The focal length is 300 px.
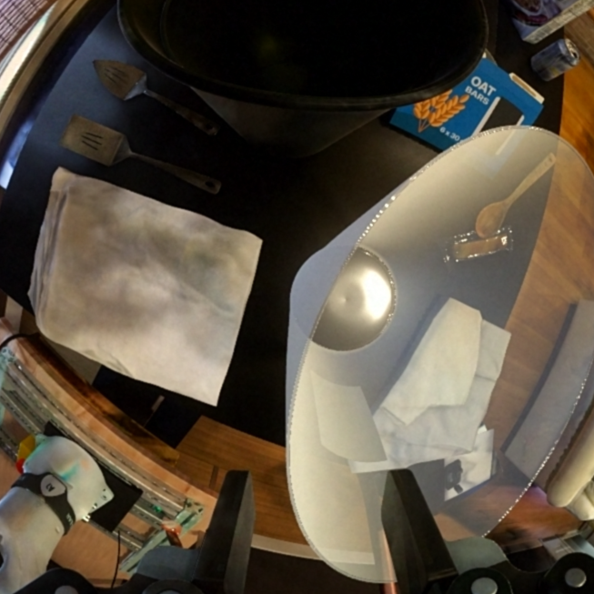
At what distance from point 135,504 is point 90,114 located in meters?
0.704

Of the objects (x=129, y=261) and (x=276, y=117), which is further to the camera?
(x=129, y=261)

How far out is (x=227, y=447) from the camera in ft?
4.157

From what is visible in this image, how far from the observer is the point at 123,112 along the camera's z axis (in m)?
0.362

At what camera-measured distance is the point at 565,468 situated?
0.898 metres

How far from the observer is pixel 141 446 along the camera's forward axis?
47.2 centimetres

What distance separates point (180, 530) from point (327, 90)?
0.807m

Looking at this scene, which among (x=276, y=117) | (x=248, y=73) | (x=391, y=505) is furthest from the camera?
(x=248, y=73)

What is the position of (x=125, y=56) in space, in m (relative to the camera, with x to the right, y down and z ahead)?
(-0.299, -0.404, 0.343)

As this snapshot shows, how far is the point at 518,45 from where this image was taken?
0.381 m

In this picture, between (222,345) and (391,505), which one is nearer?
(391,505)

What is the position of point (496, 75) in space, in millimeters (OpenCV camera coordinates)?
(272, -300, 271)

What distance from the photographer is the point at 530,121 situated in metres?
0.301

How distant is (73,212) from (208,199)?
21.1cm

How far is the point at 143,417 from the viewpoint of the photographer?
592 millimetres

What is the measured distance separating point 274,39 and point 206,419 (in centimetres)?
134.6

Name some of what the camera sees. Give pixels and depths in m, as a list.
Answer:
- slotted metal utensil [75,127]: 0.320 m
- soda can [552,60]: 0.323 m
- translucent bin [447,279]: 0.296 m
- white cloth [171,265]: 0.373 m
- pie server [135,87]: 0.354 m

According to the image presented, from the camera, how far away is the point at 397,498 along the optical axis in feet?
0.199
